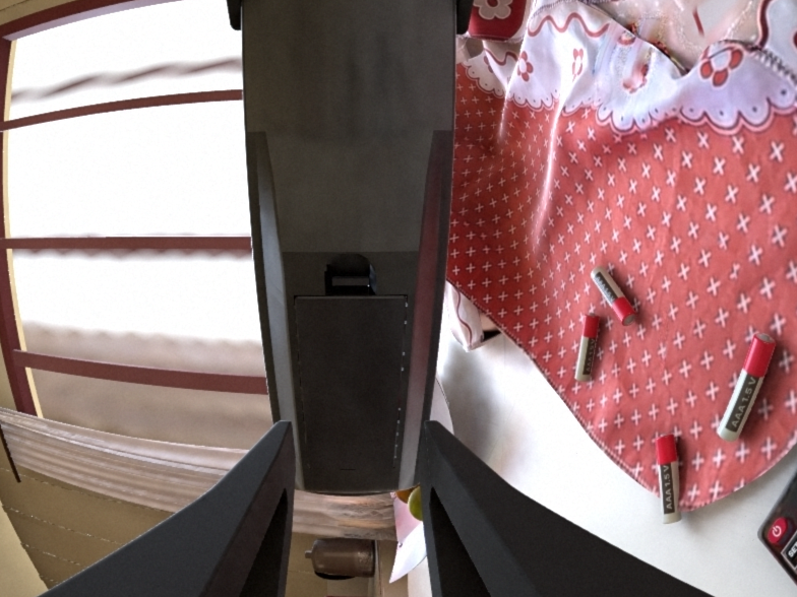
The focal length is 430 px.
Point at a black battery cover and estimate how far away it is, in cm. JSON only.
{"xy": [357, 399], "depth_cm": 10.2}
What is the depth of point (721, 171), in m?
0.128
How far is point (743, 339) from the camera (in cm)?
11.7
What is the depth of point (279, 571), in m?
0.065
